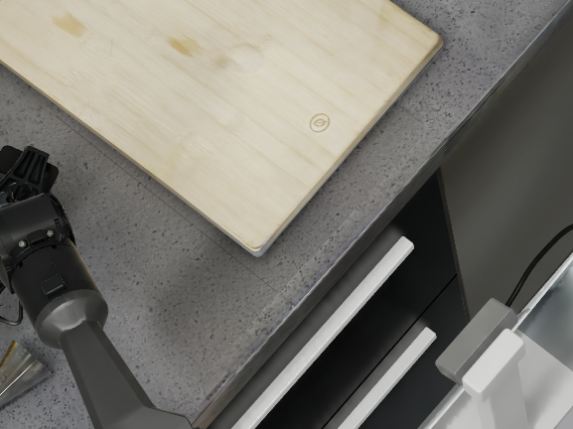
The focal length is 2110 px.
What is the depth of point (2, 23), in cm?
204.9
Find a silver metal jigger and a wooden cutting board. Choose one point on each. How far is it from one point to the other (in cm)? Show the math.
Silver metal jigger: pixel (17, 381), depth ≈ 188.3 cm
Wooden cutting board: pixel (235, 10), depth ≈ 204.2 cm
Difference in the image plane ≈ 38.4 cm
Depth difference = 204.2 - 188.3 = 15.9 cm
Total distance = √(difference in the image plane² + depth difference²) = √(38.4² + 15.9²) = 41.6 cm
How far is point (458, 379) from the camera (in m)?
1.748
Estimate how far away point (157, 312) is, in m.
1.941
